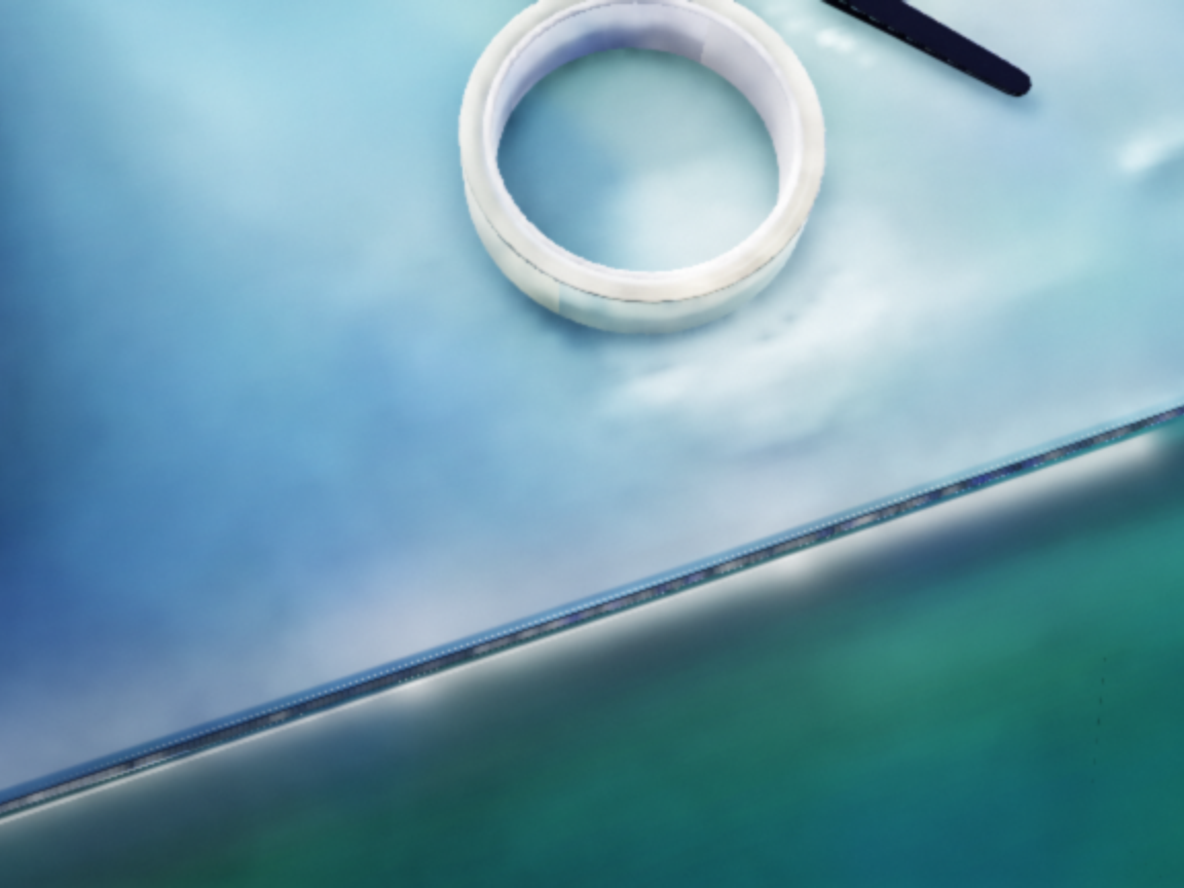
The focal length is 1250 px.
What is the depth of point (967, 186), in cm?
31.7
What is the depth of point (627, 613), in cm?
28.3
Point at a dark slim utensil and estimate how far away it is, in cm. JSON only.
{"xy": [926, 27], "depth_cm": 32.4}
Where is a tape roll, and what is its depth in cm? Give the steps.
Location: (535, 35)
Opposite edges: (463, 167), (824, 167)
Size in the image = 824 − 463 = 361 px
Real size ≈ 8.4 cm
Depth = focal length × real size ÷ size in the image = 1250 × 8.4 ÷ 361 = 29.1 cm
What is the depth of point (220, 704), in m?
0.269
